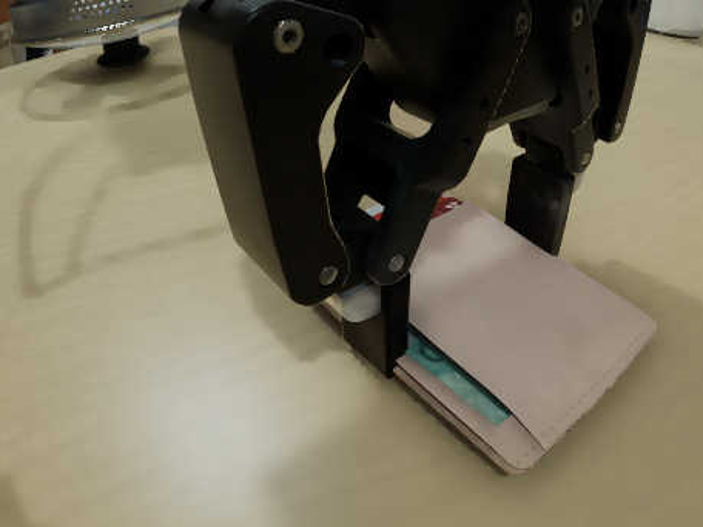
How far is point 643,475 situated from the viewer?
11.3cm

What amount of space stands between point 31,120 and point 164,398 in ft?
0.995

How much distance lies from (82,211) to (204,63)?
182mm

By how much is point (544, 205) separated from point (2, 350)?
19.9cm

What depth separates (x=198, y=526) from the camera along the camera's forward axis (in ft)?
0.368

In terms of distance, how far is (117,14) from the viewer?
32.3 centimetres

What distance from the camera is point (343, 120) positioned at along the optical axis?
0.118 meters

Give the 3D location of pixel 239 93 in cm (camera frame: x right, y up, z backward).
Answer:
(-1.7, 2.4, -7.1)

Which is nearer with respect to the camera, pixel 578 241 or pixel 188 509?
pixel 188 509

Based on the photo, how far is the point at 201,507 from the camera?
11.6cm

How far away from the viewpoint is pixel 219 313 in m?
0.171

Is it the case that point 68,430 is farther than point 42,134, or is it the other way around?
point 42,134

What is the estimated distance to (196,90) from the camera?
87mm

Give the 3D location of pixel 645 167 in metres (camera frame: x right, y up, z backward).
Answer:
(0.159, 0.051, -0.243)

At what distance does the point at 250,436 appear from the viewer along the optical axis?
0.437ft

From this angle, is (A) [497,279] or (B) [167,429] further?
(A) [497,279]

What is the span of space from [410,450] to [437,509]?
18 mm
